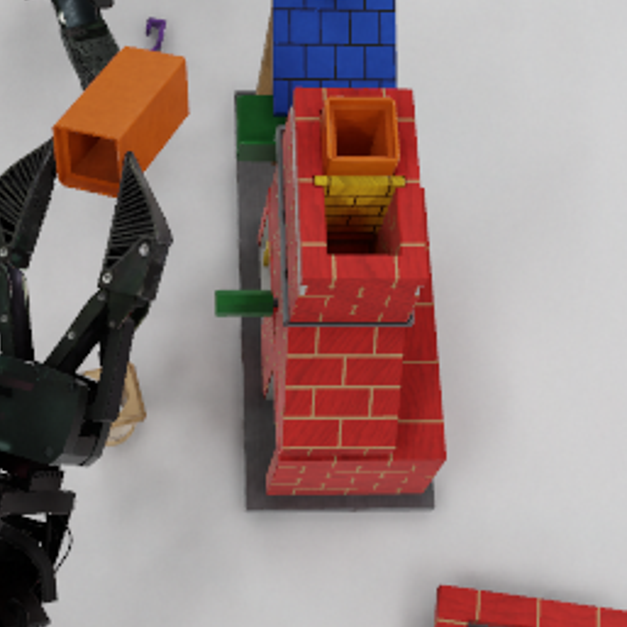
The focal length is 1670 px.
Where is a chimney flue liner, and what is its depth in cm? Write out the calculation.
Location: (128, 91)
Edges: (64, 187), (180, 56)
Apparent size = √((180 - 64)² + (187 - 56)²) = 175 px
Actual size ≈ 10.2 cm
Distance from the camera = focal length · actual size / apparent size = 1670 · 10.2 / 175 = 97.3 cm
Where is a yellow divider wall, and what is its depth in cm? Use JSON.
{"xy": [350, 198], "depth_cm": 98.9}
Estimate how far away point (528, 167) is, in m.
1.28
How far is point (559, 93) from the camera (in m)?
1.31
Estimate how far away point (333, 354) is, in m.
1.02
